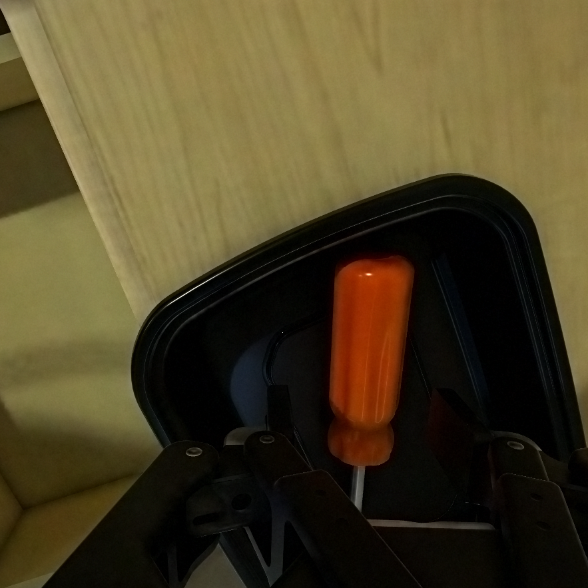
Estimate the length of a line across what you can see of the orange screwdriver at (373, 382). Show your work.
Actual size ~ 3.0 cm
Edge pixels: (329, 377), (400, 385)
Size in the image = sqrt((400 - 329)**2 + (385 - 377)**2) = 71 px
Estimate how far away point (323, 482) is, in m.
0.096
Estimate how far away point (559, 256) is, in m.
0.209
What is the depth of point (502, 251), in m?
0.165
